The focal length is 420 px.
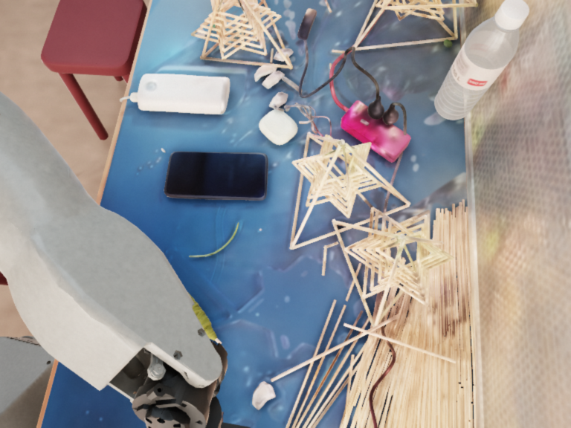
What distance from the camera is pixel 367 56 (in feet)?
2.477

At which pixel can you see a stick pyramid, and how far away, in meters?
[256,9], 0.723 meters

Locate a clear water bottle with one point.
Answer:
[486,50]

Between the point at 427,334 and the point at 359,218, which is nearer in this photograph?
the point at 427,334

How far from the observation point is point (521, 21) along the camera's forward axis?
49.1 cm

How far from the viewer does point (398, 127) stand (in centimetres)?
70.5

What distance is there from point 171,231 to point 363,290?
0.313 m

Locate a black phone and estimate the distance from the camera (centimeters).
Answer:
(184, 170), 68.7 centimeters

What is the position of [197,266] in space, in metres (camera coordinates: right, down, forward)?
(-0.136, 0.081, 0.644)

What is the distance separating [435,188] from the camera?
66.6 centimetres

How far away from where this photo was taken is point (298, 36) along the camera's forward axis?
76.3 cm

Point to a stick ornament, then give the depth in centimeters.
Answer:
(424,268), 56.1 centimeters

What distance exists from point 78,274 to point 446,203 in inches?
21.20

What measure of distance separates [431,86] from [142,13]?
1029 mm

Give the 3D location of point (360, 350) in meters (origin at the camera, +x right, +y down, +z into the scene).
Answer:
(0.106, 0.194, 0.593)

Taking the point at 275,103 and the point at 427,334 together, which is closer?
the point at 427,334

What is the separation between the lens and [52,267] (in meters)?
0.305

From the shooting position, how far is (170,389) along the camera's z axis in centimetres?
31.6

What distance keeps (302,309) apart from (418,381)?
0.183 metres

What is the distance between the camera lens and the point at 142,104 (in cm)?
71.7

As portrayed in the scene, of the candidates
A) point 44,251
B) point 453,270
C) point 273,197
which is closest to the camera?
point 44,251
